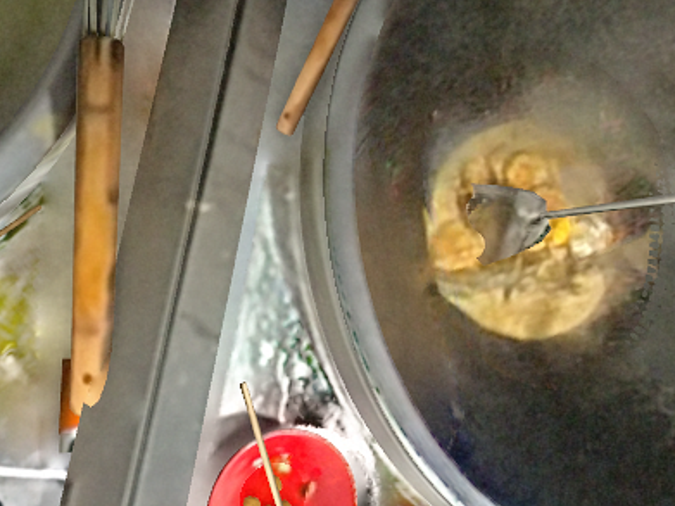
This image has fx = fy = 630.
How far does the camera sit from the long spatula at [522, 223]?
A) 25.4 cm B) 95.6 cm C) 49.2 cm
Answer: B
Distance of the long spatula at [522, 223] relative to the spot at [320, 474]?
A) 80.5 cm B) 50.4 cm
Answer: B
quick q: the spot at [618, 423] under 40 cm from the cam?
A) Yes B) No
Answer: B
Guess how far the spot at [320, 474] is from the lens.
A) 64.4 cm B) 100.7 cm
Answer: A
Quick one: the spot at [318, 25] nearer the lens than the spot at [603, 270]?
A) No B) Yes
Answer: B
